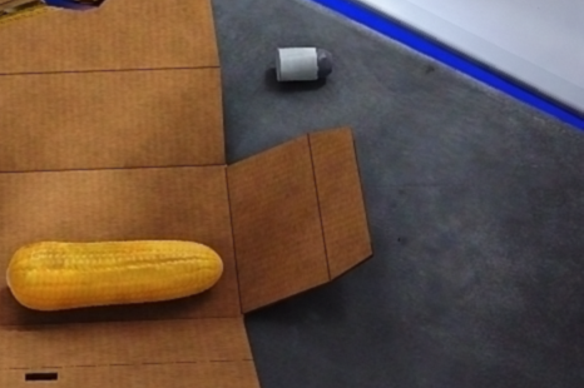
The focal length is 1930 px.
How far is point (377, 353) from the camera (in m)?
1.187
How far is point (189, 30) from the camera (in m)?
1.309
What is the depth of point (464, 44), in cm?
137.2
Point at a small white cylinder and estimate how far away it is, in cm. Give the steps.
Position in the image: (310, 66)
Edge pixels: (275, 64), (332, 64)
Size in pixels = 332 - 275 = 57 px
Physical size ≈ 3.9 cm
Distance = focal length * physical size / size in pixels = 1930 * 3.9 / 57 = 132.1 cm
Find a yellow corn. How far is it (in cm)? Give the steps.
Position in the image: (77, 264)
Edge pixels: (6, 276), (221, 273)
Size in pixels = sqrt((221 - 6)^2 + (276 - 273)^2) = 215 px
Physical size ≈ 13.3 cm
Distance = focal length * physical size / size in pixels = 1930 * 13.3 / 215 = 119.4 cm
